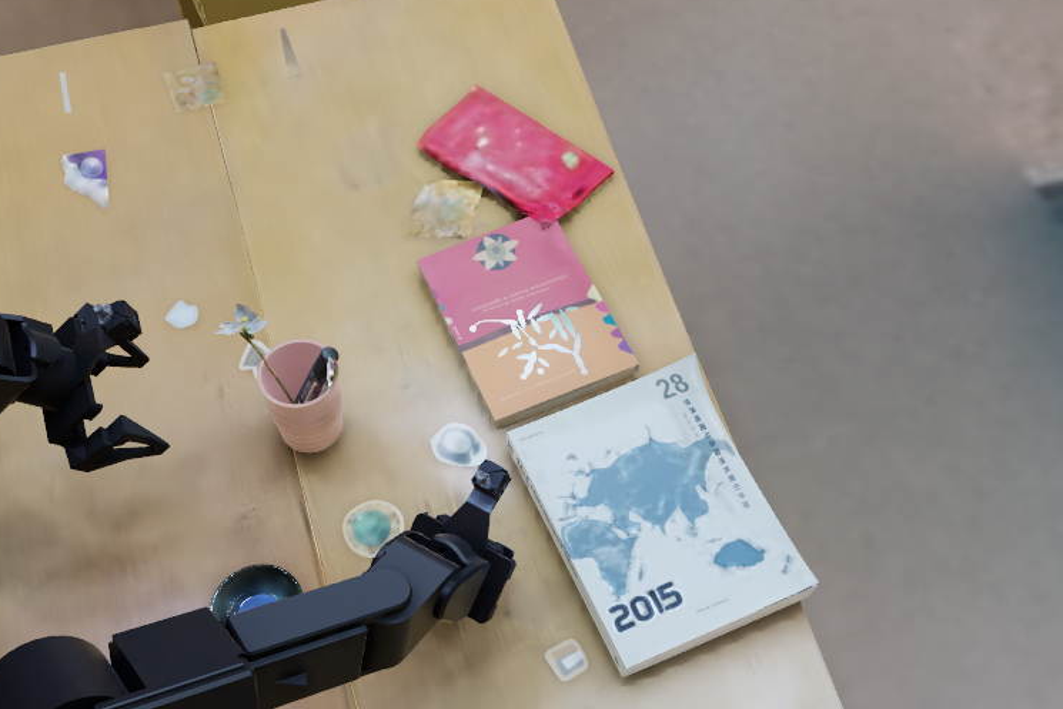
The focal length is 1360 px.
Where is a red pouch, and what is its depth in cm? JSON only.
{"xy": [491, 137], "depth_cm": 159.8}
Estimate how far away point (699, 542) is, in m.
1.32
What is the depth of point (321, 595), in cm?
107.6
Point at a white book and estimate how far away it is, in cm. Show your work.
Location: (629, 527)
Opposite edges: (563, 560), (747, 470)
Size in pixels = √((747 - 563)² + (560 - 470)²) = 205 px
True size ≈ 20.6 cm
Distance from the camera = focal length · true size / size in pixels = 1360 · 20.6 / 205 = 136.7 cm
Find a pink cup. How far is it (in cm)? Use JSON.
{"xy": [317, 421], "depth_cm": 134.9}
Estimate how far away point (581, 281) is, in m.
1.49
